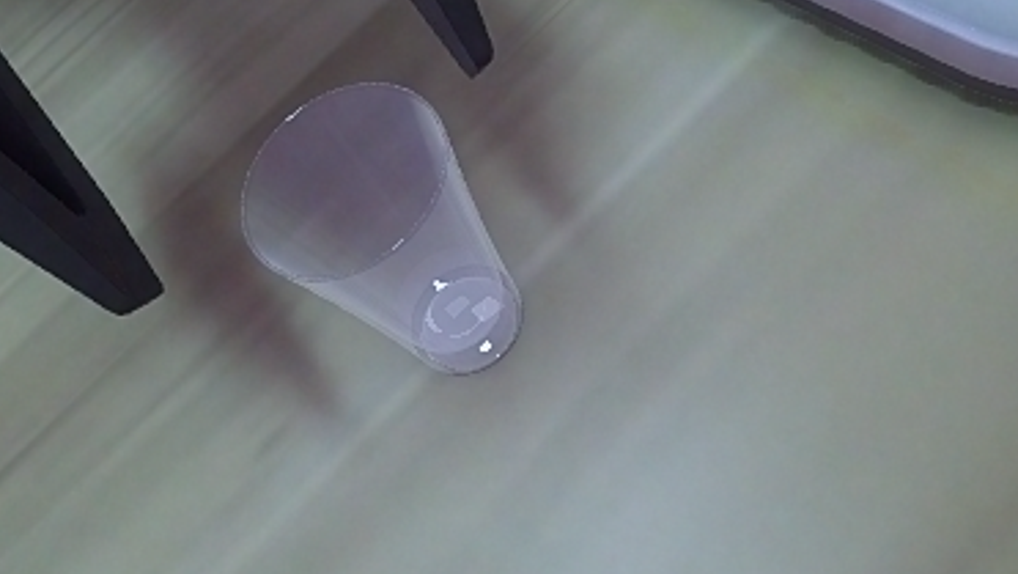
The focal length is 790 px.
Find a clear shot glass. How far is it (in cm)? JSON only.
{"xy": [369, 157], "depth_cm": 13.2}
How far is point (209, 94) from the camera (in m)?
0.215
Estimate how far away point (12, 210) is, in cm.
9.7
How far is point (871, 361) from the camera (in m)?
0.132
